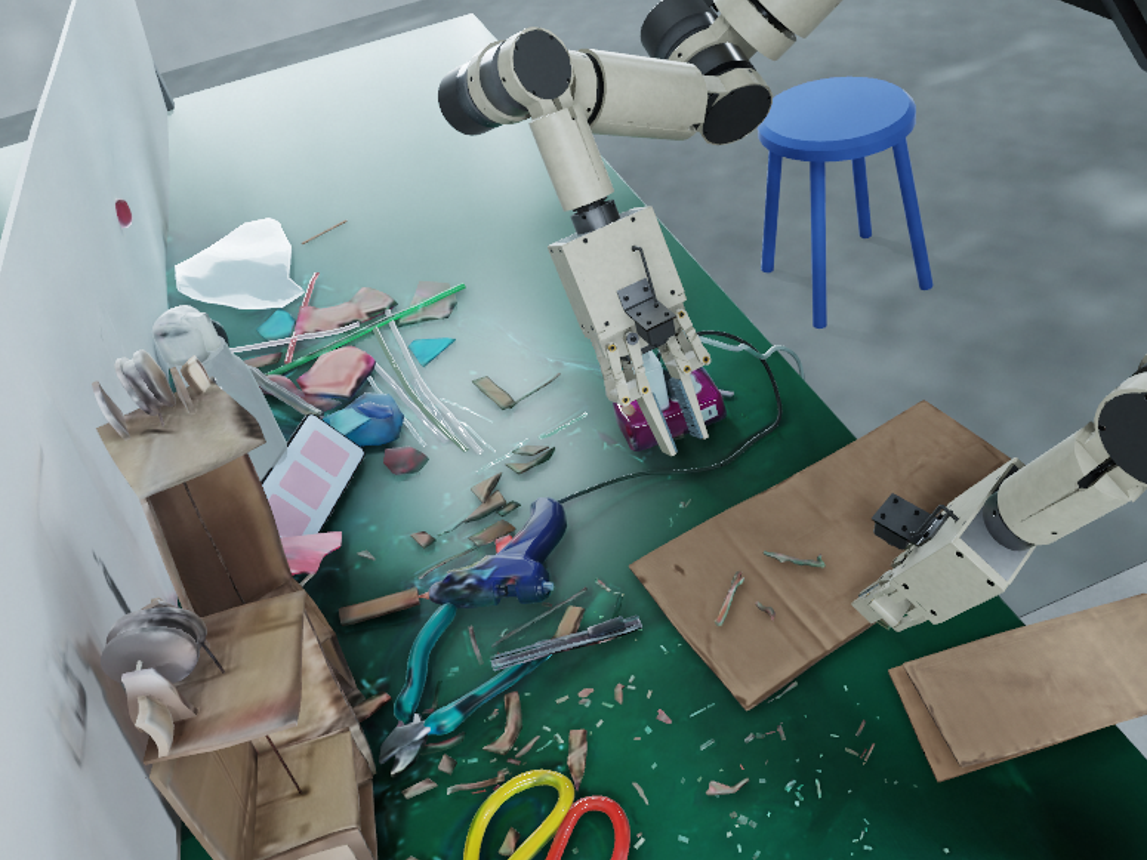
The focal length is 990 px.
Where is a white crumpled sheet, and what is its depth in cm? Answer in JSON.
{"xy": [243, 279], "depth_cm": 141.8}
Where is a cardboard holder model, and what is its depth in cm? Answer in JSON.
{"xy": [236, 680], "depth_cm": 59.2}
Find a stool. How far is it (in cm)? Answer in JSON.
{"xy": [799, 126], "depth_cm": 207.7}
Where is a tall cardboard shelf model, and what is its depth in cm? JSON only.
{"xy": [215, 440], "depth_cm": 64.2}
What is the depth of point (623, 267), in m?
0.777
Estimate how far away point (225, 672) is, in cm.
59.8
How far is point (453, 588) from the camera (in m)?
0.886
